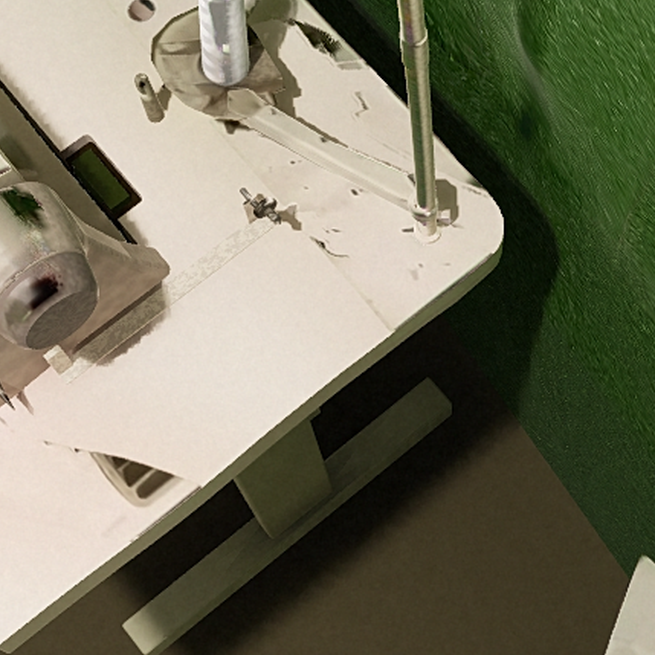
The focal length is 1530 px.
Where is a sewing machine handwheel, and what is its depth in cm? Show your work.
Position in the image: (38, 292)
Edge pixels: (3, 336), (91, 270)
Span in the image = √((91 - 3)² + (336 - 270)²) = 110 px
Real span ≈ 7.9 cm
Depth = focal length × real span / span in the image = 1530 × 7.9 / 110 = 109.9 cm
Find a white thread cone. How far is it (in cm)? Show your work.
Position in the image: (231, 22)
Edge pixels: (200, 28), (245, 25)
Span in the image = √((245 - 200)² + (28 - 25)²) = 45 px
Real span ≈ 3.8 cm
Depth = focal length × real span / span in the image = 1530 × 3.8 / 45 = 129.2 cm
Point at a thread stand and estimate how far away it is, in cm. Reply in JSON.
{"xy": [182, 45], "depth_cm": 133.7}
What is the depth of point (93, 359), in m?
1.28
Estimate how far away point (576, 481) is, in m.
1.92
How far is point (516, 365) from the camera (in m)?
1.85
